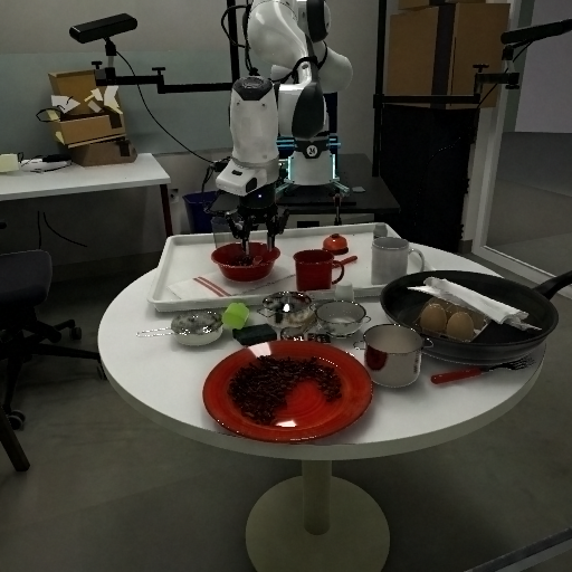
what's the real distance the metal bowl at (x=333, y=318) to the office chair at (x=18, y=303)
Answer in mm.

1338 millimeters.

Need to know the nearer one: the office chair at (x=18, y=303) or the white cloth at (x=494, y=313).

The white cloth.

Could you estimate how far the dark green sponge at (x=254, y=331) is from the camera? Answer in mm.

923 millimeters.

